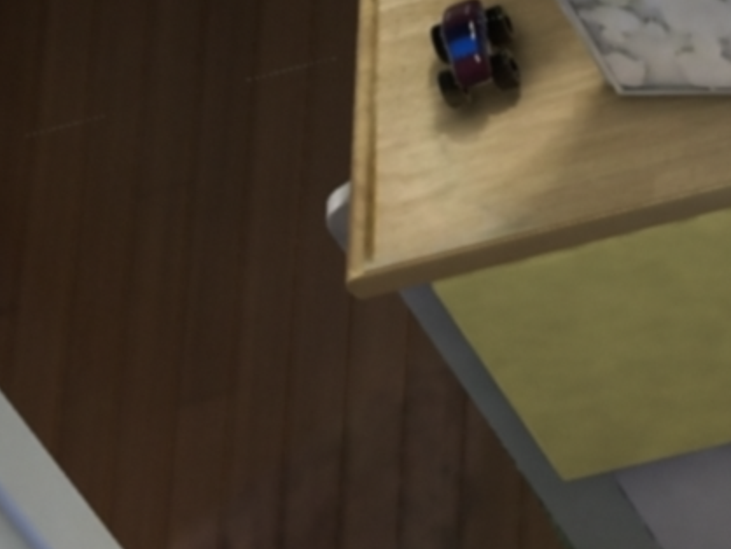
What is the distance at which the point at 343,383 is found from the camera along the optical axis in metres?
5.778

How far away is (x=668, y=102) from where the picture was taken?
4550 millimetres

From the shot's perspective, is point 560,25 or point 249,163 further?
point 249,163

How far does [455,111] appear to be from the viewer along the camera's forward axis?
463.0 centimetres

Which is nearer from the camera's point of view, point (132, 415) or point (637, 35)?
point (637, 35)

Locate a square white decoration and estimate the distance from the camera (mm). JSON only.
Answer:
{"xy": [661, 37], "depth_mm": 4498}

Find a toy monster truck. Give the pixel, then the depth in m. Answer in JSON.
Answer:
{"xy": [453, 46], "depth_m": 4.605}

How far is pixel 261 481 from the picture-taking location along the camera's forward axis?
18.855ft

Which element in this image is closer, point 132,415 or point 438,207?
point 438,207

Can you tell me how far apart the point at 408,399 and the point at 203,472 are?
0.195m

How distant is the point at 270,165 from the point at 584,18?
1.493 metres

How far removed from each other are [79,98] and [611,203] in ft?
5.520

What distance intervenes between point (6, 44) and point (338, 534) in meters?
0.771

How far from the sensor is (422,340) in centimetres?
577.1

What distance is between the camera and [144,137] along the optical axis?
607.0cm

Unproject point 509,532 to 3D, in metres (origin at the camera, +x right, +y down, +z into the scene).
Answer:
(0.122, 0.217, 5.593)

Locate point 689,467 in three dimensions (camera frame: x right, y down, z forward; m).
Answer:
(0.233, 0.139, 4.762)

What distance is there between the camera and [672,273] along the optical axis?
14.953 feet

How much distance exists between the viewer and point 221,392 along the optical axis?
229.62 inches
